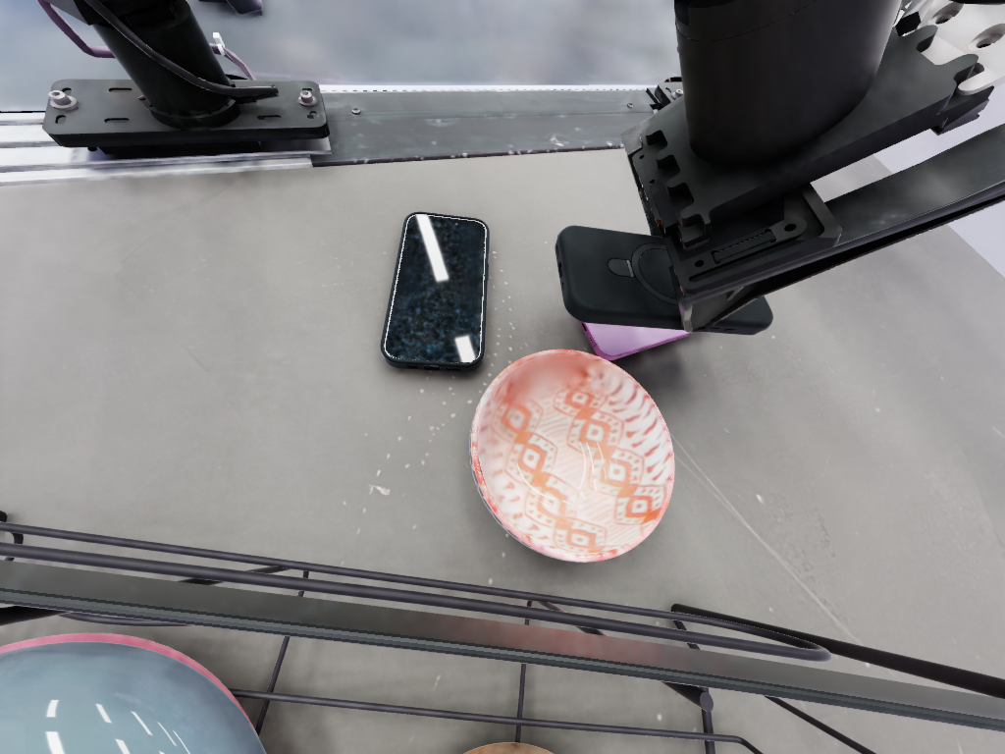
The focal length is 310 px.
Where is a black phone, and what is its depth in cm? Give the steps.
Location: (443, 323)
Endpoints: (395, 285), (483, 291)
Size in pixels = sqrt((483 - 395)^2 + (291 - 285)^2) = 88 px
Real size ≈ 7.0 cm
Depth = focal length * real size / size in pixels = 310 * 7.0 / 88 = 24.7 cm
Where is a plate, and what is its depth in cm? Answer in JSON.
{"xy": [84, 636], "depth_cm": 13.2}
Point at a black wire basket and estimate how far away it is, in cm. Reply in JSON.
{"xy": [135, 606], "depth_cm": 4.8}
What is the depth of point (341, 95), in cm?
34.6
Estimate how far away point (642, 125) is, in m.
0.184
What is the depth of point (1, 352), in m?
0.201
